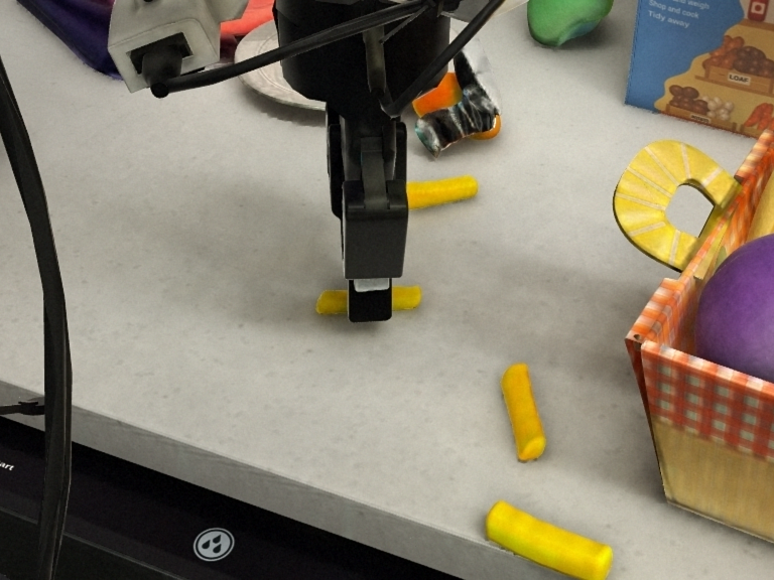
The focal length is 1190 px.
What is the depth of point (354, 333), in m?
0.606
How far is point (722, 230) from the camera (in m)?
0.506
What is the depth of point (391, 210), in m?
0.501
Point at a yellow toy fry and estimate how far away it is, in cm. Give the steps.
Position in the image: (532, 543)
Edges: (486, 518), (609, 570)
Size in the image = sqrt((609 - 486)**2 + (570 - 518)**2) = 134 px
Physical size ~ 5.3 cm
Depth = focal length * physical size / size in the image = 1190 * 5.3 / 134 = 47.1 cm
